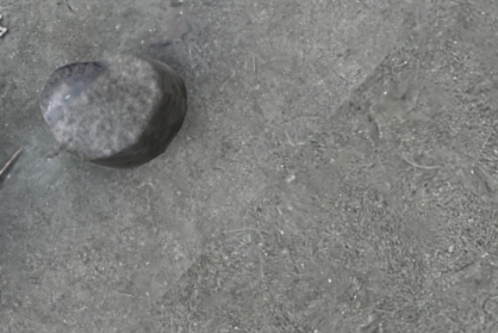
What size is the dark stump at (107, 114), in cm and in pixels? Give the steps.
True span ≈ 26.1 cm
Edges: (48, 124), (186, 101)
Span in the image = √((186 − 48)² + (124 − 101)²) = 140 px
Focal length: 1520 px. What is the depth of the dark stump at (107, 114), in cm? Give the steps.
Depth = focal length × true span ÷ span in the image = 1520 × 26.1 ÷ 140 = 283.4 cm
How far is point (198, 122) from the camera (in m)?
2.842
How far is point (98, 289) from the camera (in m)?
2.865
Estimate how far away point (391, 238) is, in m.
2.687
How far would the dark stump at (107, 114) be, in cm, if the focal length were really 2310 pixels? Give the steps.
Depth = focal length × true span ÷ span in the image = 2310 × 26.1 ÷ 140 = 430.6 cm
